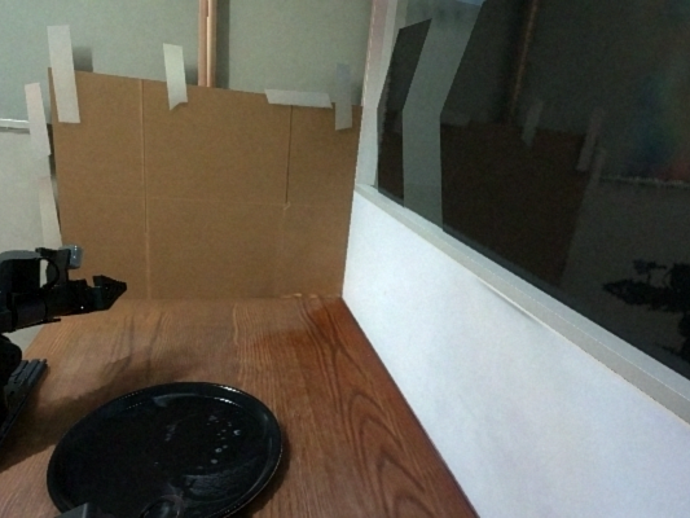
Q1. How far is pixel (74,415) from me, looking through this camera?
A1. around 2.9 feet

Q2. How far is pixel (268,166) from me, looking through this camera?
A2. around 4.4 feet

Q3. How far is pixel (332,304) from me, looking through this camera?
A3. around 4.8 feet

